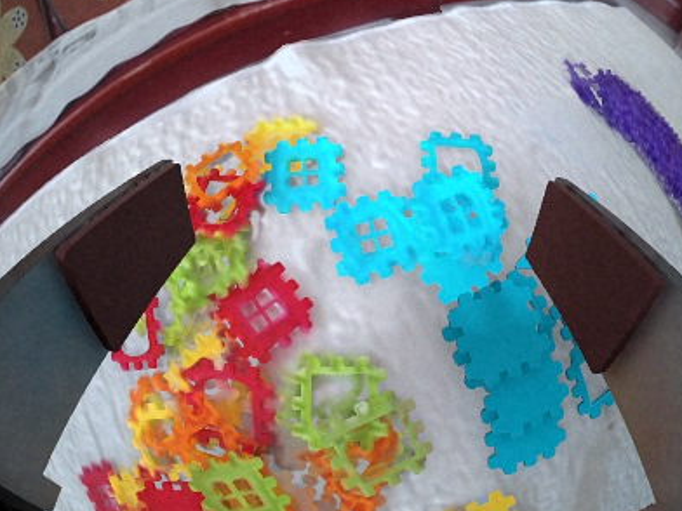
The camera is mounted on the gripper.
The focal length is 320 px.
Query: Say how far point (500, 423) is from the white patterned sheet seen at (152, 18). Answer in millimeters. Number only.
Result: 916
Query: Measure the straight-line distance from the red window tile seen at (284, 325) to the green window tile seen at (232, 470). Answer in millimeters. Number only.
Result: 92
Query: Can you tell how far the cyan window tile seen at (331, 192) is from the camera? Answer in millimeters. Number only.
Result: 204
